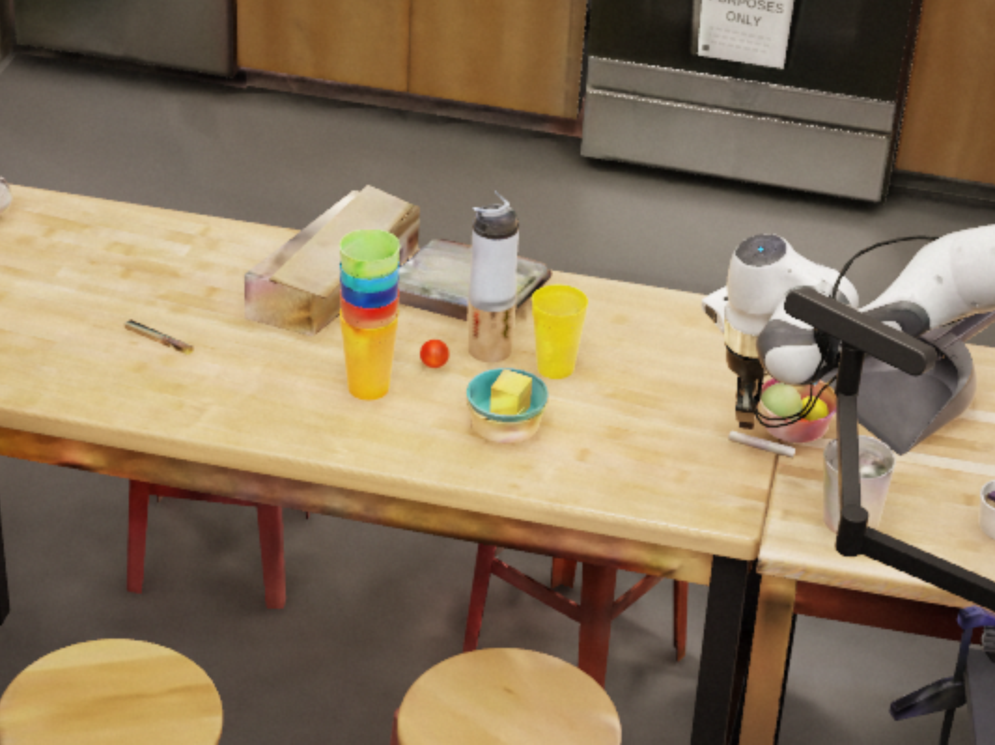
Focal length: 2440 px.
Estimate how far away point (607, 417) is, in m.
3.667
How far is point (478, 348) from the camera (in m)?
3.759
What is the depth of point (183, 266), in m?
3.973
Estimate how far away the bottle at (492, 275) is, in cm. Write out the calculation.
True size ≈ 7.0 cm
Edge pixels: (470, 275), (516, 277)
Size in pixels = √((516 - 470)² + (277 - 275)²) = 46 px
Depth = focal length × true size / size in pixels = 2440 × 7.0 / 46 = 371.3 cm
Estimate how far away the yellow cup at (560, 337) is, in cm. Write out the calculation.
True size ≈ 14.4 cm
Edge pixels: (560, 284), (560, 378)
Size in pixels = 378 - 284 = 94 px
Depth = focal length × true size / size in pixels = 2440 × 14.4 / 94 = 373.8 cm
